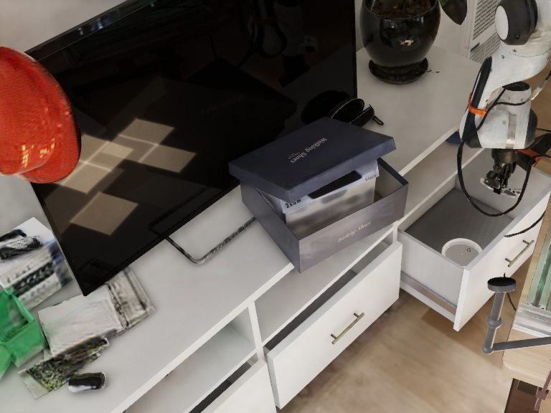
Prompt: what is distance between the spot at pixel (x=23, y=357) and the spot at pixel (x=283, y=378)
Give it in m. Return JSON.
Response: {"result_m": 0.67}

Prompt: How much distance lies between the spot at pixel (x=501, y=330) and the spot at pixel (x=500, y=53), point to point (m)? Return JSON.
Response: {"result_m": 0.96}

Prompt: Work out how far the spot at pixel (x=298, y=400) is from the camera's viewpoint. Give it in m. Return JSON.
Response: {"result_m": 2.01}

